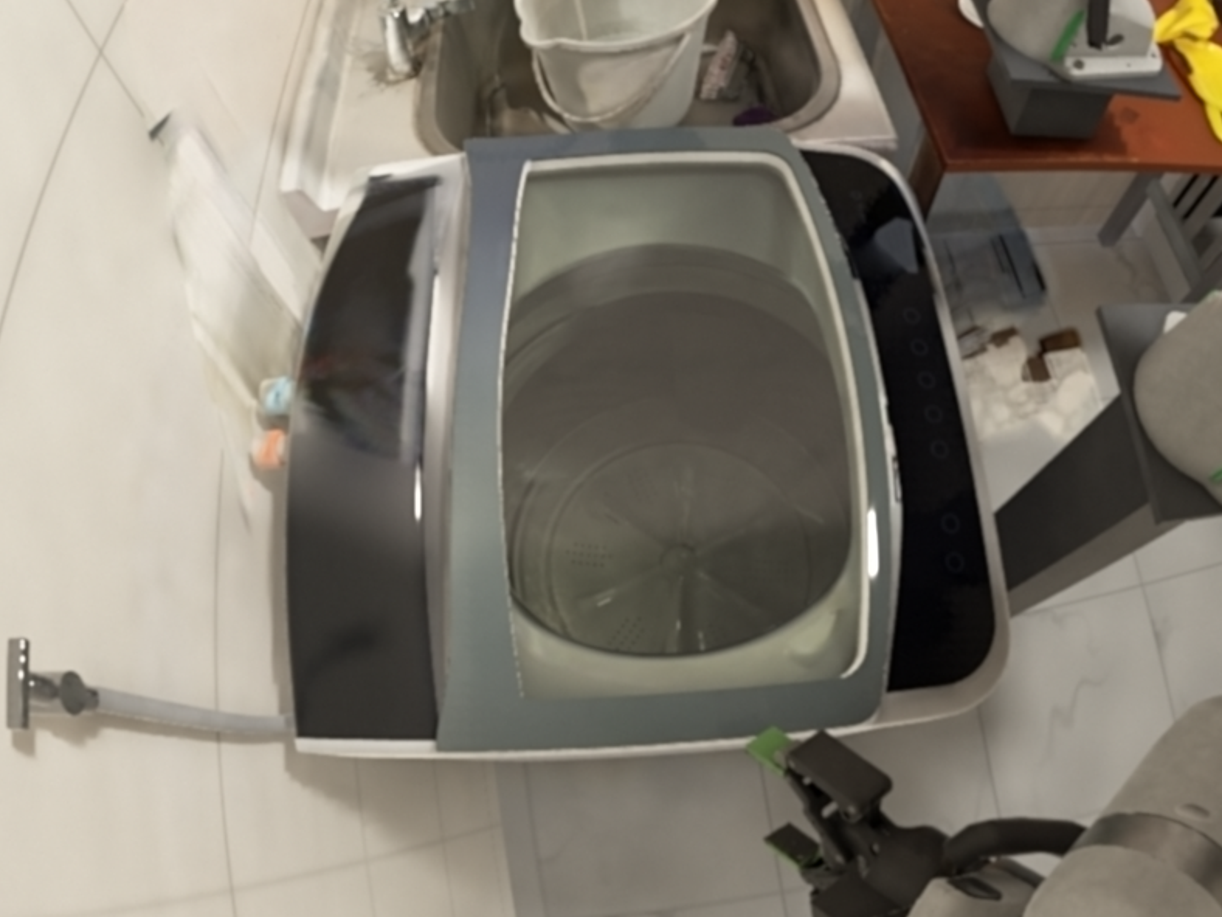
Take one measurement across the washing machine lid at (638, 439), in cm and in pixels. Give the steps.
Physical span ≈ 36.3 cm
Opposite edges: (451, 439), (885, 439)
Span in pixels = 885 − 451 = 434 px
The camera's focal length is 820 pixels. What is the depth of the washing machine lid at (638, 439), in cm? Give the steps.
Depth = focal length × physical span ÷ span in pixels = 820 × 36.3 ÷ 434 = 68.6 cm
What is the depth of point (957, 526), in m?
0.69
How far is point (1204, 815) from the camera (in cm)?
26.3
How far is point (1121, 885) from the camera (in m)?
0.25
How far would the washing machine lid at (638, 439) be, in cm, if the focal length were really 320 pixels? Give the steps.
Depth = focal length × physical span ÷ span in pixels = 320 × 36.3 ÷ 434 = 26.8 cm
